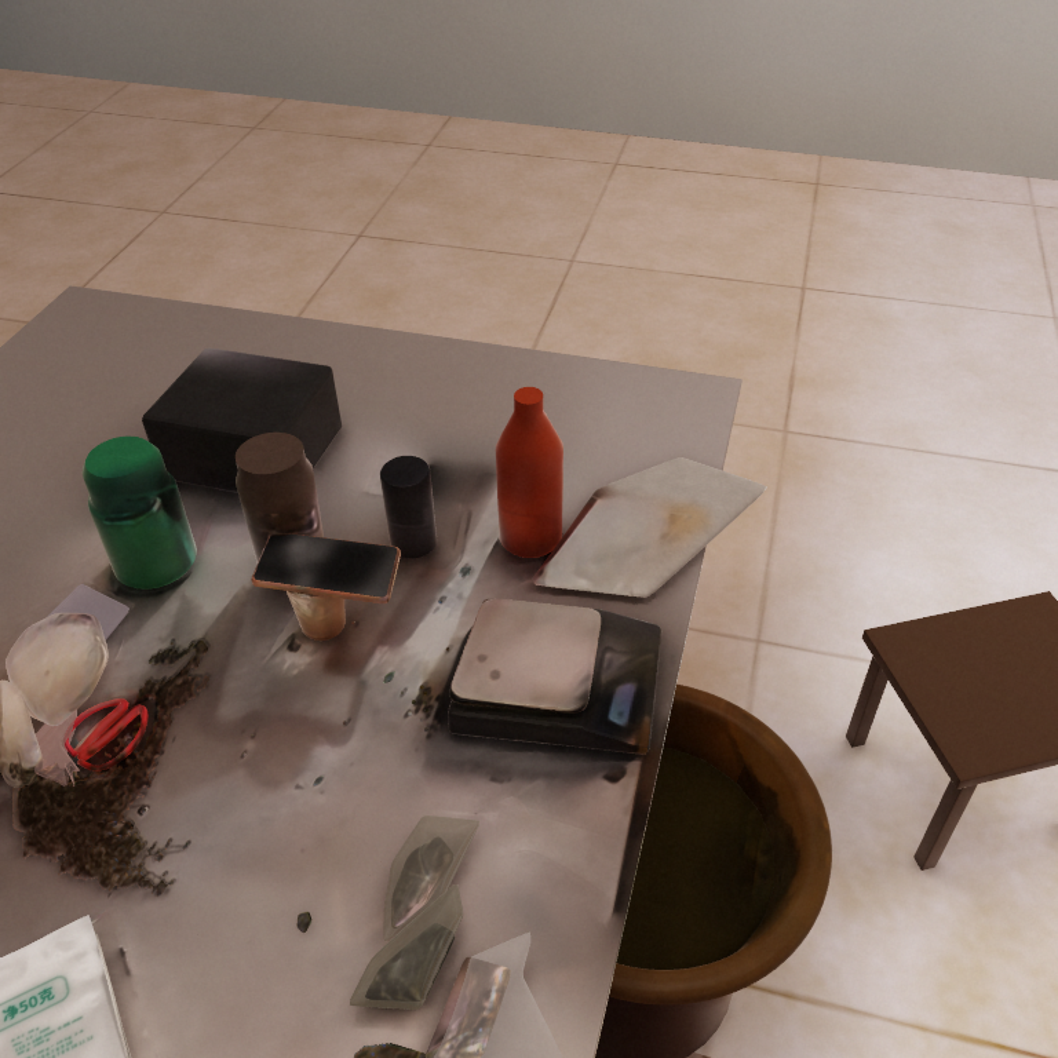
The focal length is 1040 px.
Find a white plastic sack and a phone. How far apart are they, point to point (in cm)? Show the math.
White plastic sack: pixel (40, 657), depth: about 113.6 cm
Phone: pixel (287, 559), depth: about 120.5 cm
Gap across the image: about 27.3 cm
Depth gap = 120.5 - 113.6 = 6.9 cm
Distance = sqrt(gap across the image^2 + depth gap^2) = sqrt(27.3^2 + 6.9^2) = 28.2 cm
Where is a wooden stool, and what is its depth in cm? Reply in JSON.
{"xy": [993, 649], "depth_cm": 146.0}
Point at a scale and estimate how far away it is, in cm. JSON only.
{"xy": [615, 677], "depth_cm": 116.1}
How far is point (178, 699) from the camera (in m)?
1.18
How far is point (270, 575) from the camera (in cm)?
118.8
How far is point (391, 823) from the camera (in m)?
1.06
